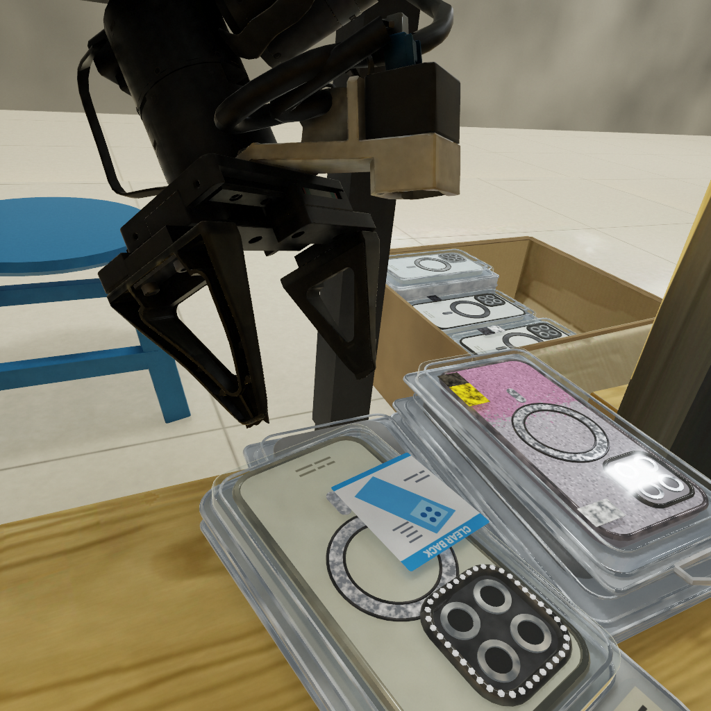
more remote of the surface at column 40, row 215 and the surface at column 355, row 217 = the surface at column 40, row 215
measured depth of the pack at column 412, row 271 = 78 cm
the surface at column 287, row 37 camera range = 25 cm
Euclidean distance the surface at column 40, row 215 to the pack at column 412, row 271 = 49 cm
nearest pick (the surface at column 602, row 298, the surface at column 236, row 240) = the surface at column 236, row 240
distance the surface at column 219, row 382 to the surface at column 287, row 37 = 16 cm
